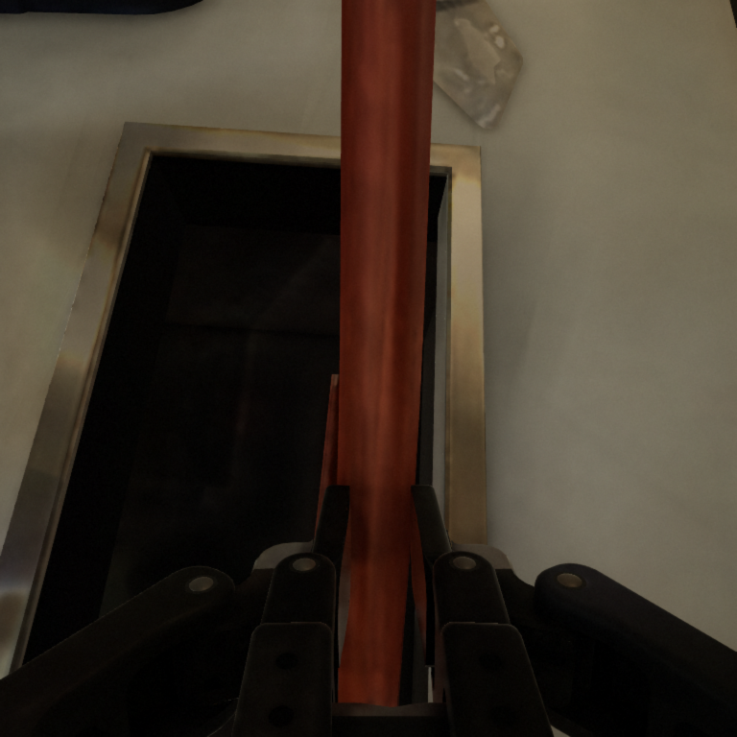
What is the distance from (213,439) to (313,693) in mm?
514

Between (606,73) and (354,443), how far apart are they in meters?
0.282

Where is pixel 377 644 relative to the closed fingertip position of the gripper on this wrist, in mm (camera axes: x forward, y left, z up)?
(5, 0, -38)

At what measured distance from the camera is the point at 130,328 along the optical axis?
0.881 ft

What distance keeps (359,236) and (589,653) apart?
3.89 inches

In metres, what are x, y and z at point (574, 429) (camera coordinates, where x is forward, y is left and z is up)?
(0.233, -0.087, -0.026)

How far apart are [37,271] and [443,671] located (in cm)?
25.4

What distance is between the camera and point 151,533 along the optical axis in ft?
1.728

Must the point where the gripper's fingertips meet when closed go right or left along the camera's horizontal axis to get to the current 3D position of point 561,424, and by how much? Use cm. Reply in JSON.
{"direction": "right", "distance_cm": 7.9}

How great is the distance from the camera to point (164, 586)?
99mm

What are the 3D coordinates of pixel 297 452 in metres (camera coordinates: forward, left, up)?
(0.558, 0.073, -0.085)

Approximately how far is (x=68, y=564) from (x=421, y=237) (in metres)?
0.200

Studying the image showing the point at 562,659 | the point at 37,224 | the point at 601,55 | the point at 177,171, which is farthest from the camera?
the point at 601,55

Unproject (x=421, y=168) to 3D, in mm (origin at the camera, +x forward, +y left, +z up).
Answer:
(129, -12, 47)

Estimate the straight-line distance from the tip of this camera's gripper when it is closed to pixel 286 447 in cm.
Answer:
41.9

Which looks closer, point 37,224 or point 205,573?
point 205,573

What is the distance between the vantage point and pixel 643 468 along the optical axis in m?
0.227

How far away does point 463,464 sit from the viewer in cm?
22.4

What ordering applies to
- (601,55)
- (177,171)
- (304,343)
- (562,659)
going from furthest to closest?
(304,343), (601,55), (177,171), (562,659)

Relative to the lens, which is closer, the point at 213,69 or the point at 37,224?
the point at 37,224

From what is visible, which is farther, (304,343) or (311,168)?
(304,343)

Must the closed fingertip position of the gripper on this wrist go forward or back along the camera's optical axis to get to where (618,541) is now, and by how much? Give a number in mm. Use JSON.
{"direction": "forward", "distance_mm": 65}

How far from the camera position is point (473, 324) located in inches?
9.73

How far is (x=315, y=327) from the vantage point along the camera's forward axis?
59.2 centimetres

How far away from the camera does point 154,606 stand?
0.094 meters

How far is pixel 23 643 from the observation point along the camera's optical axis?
19.9 centimetres

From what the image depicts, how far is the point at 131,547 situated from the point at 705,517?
48.2 cm
